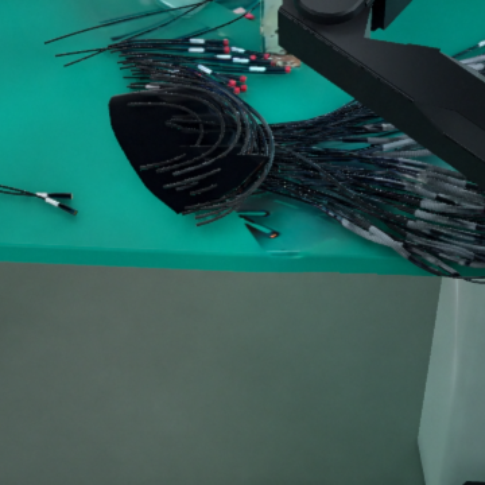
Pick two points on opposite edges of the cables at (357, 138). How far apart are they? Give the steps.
Physical span ≈ 14.2 cm
Edge pixels: (289, 137), (399, 140)
Apparent span = sqrt((399 - 289)^2 + (140 - 137)^2) = 110 px
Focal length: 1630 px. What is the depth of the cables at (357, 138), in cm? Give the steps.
Depth = focal length * physical span / apparent span = 1630 * 14.2 / 110 = 210.4 cm
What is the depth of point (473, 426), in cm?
241.9
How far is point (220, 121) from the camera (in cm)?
211.4
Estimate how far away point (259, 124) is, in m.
2.134
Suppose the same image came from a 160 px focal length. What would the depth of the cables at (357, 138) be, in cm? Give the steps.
Depth = focal length * physical span / apparent span = 160 * 14.2 / 110 = 20.7 cm
